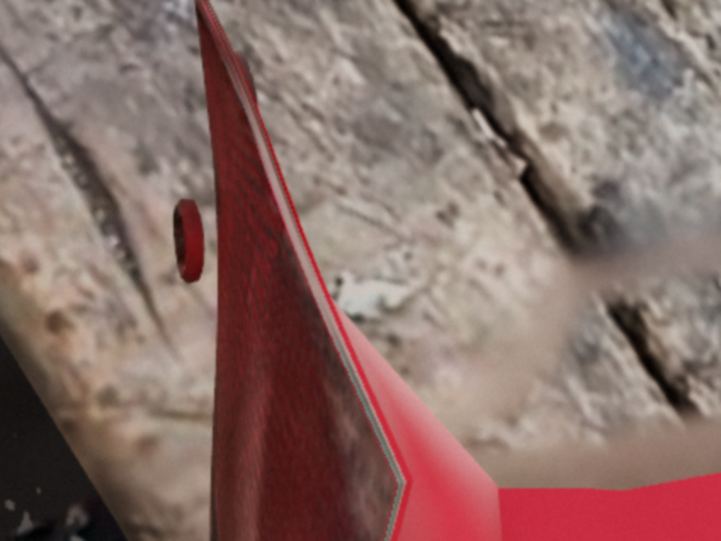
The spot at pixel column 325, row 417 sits 208 mm from the camera.
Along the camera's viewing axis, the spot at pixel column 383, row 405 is 279 mm out.
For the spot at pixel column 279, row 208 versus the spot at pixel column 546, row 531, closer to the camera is the spot at pixel column 279, row 208.
